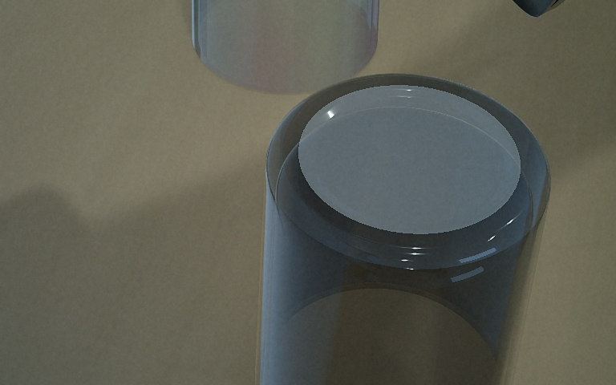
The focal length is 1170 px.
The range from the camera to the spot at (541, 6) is 0.166m.
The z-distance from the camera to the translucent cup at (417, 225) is 0.258m.
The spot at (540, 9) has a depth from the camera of 0.166m.
